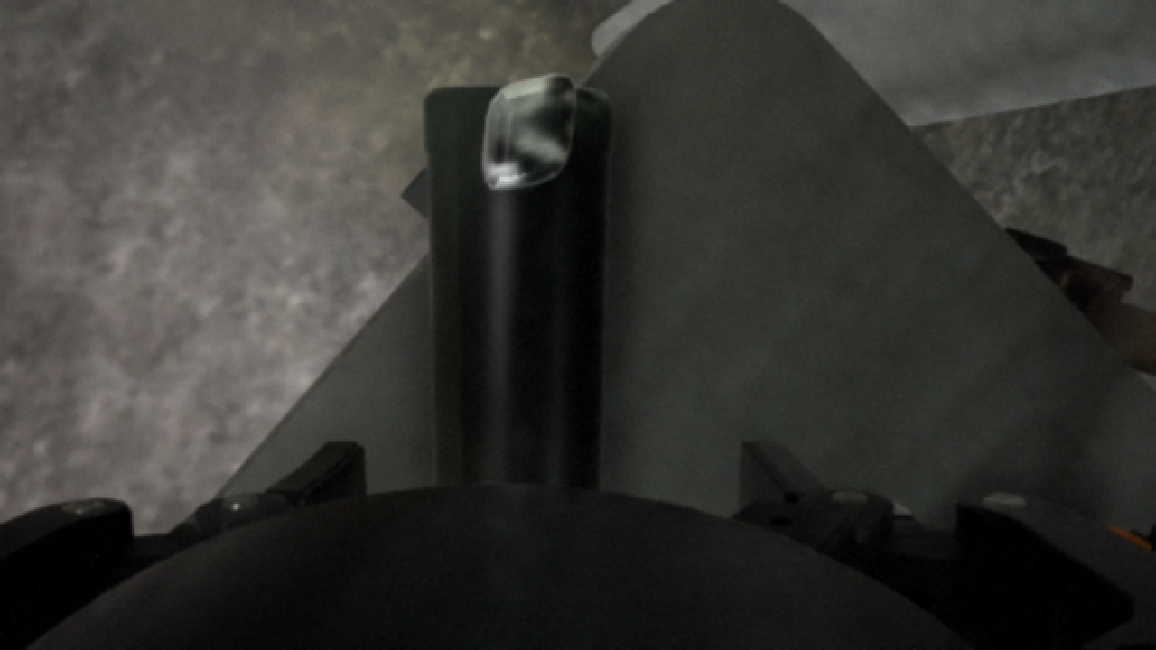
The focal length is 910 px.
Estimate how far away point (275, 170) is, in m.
1.123
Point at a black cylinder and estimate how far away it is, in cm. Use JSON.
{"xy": [497, 181], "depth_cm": 16.4}
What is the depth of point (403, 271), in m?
1.174
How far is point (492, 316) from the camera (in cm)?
18.6
